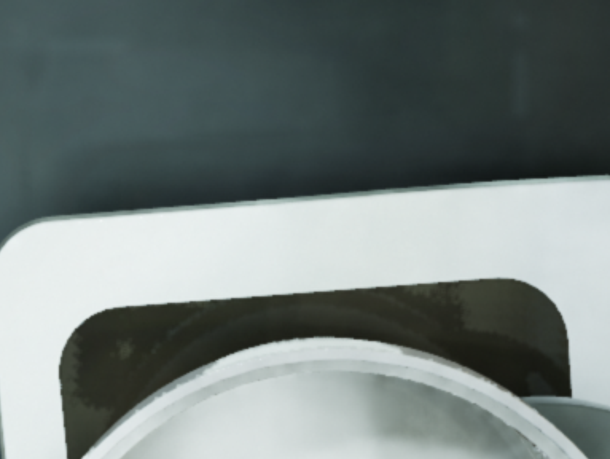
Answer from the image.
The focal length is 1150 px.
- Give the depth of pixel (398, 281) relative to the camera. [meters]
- It's roughly 0.252 m from the lens.
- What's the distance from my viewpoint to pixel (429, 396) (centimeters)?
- Somewhere near 24.9 cm.
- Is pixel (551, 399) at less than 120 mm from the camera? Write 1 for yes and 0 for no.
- 0
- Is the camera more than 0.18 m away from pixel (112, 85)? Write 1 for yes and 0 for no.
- 1
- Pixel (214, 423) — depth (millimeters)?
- It's 248 mm away.
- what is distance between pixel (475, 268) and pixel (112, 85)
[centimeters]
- Best guess: 9.9 cm.
